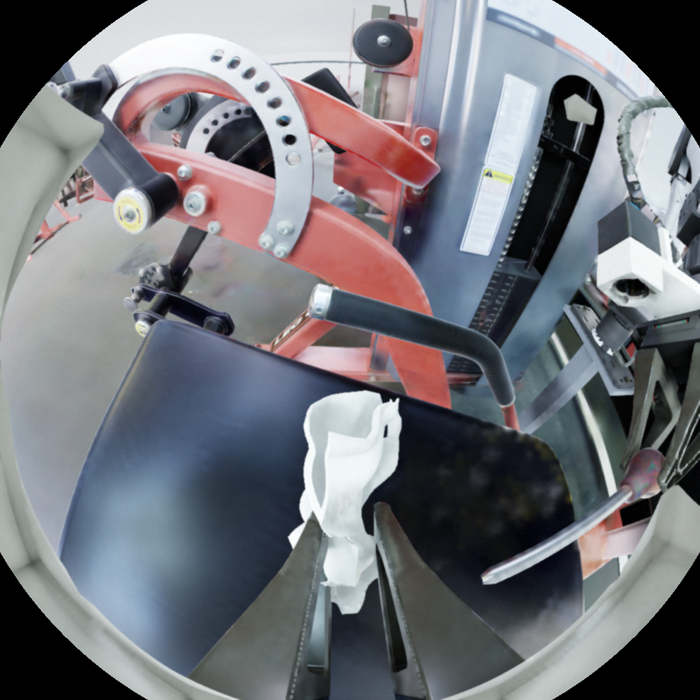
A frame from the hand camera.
distance from the black handle seen at <396, 327> to the black pulley seen at <387, 47> is roughly 51.2 centimeters
Of pixel <285, 173> and the white wipe seen at <349, 435>, the camera is farther from pixel <285, 173>.
Measured from the camera, the black handle seen at <396, 327> is 28.7 centimeters away.
From where the picture was taken, the black pulley seen at <387, 47> is about 27.9 centimeters away.
